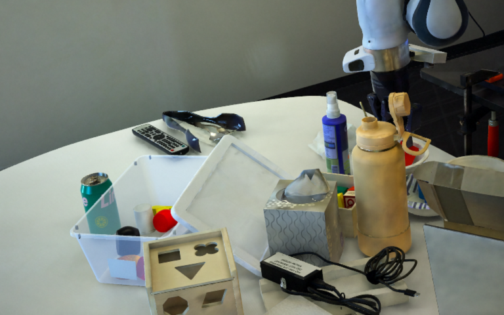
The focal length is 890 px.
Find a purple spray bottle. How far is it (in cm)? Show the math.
Location: (339, 135)
Endpoints: (324, 143), (348, 141)
Size in the image = sqrt((348 - 324)^2 + (143 - 141)^2) = 24 px
Physical size: about 5.0 cm
Distance from the camera = focal length * physical size / size in the image = 890 * 5.0 / 24 = 185.4 cm
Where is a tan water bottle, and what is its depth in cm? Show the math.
Location: (378, 196)
Endpoints: (355, 201), (407, 197)
Size in the image = sqrt((407 - 355)^2 + (201 - 197)^2) = 52 px
Physical size: about 8.9 cm
Distance from the camera = focal length * physical size / size in the image = 890 * 8.9 / 52 = 152.3 cm
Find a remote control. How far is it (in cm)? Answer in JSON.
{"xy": [151, 136], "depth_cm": 215.0}
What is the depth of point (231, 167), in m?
1.741
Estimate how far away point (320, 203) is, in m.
1.507
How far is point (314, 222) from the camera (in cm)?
149.5
